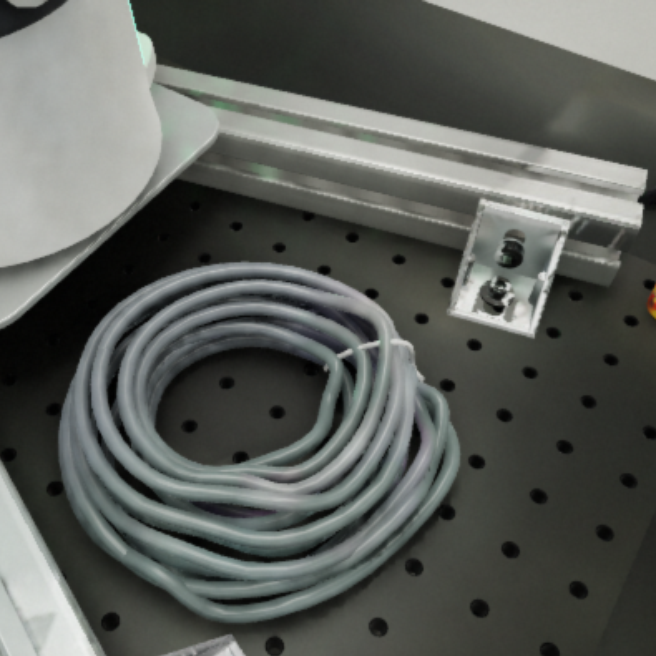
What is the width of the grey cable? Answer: 0.133 metres
